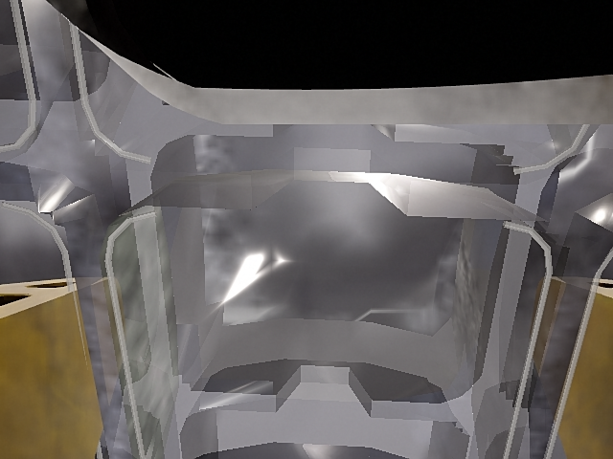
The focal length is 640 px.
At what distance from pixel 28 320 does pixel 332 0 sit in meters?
0.066

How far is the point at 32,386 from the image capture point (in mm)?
78

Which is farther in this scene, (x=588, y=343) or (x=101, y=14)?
(x=588, y=343)

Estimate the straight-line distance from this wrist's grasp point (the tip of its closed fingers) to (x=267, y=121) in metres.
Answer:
0.089

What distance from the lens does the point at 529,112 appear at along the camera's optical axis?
21 mm

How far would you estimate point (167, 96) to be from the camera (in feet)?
0.069

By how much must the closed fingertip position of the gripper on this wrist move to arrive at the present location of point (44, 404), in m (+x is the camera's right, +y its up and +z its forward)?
(-0.036, -0.009, -0.029)

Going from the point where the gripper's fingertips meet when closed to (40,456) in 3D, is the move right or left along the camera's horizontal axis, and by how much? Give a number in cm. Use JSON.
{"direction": "left", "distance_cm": 3.6}

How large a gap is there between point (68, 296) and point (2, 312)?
14mm

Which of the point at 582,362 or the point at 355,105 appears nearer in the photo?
the point at 355,105

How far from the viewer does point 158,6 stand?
0.024 metres

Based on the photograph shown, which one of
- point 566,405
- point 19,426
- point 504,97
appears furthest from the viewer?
point 566,405

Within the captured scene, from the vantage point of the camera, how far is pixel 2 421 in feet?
0.233

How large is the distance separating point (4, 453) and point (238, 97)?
0.223 feet

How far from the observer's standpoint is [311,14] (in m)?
0.024

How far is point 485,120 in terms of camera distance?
2.2 centimetres

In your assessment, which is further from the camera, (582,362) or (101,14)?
(582,362)

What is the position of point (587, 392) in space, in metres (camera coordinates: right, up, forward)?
(0.040, -0.023, 0.091)

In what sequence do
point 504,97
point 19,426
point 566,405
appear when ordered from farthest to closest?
point 566,405
point 19,426
point 504,97

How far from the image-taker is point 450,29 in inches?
0.93

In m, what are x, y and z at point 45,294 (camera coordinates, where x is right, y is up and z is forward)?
(-0.035, -0.009, 0.087)

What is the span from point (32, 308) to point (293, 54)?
65mm

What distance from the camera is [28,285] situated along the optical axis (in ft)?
0.313

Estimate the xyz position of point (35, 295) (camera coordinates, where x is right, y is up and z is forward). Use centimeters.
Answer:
(-3.6, -0.9, 8.6)
